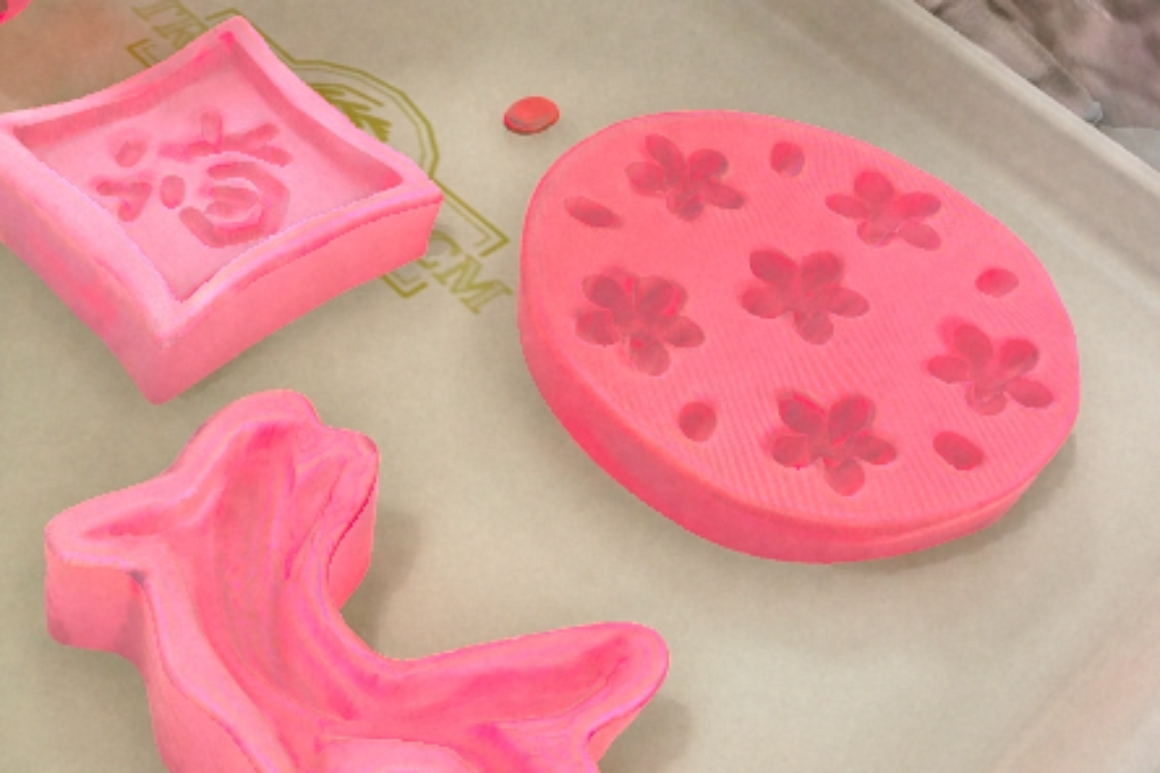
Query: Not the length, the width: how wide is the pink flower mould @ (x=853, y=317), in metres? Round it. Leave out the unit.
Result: 0.10
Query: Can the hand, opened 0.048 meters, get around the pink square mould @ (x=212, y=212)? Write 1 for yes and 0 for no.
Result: 0
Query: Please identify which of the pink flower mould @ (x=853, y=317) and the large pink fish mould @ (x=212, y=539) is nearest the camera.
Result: large pink fish mould
